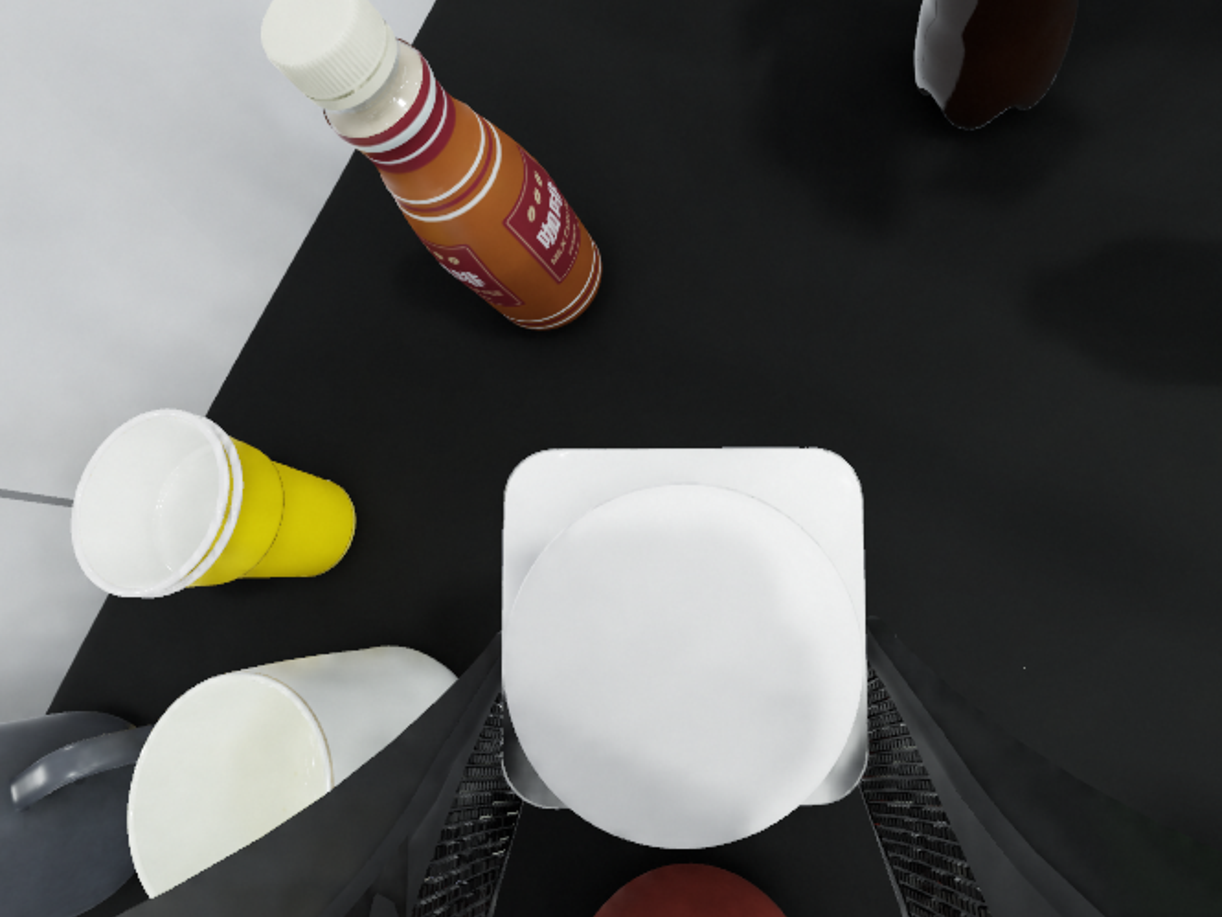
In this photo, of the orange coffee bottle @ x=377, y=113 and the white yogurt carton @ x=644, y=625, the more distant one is the orange coffee bottle.
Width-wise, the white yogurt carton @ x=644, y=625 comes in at 4.0 cm.
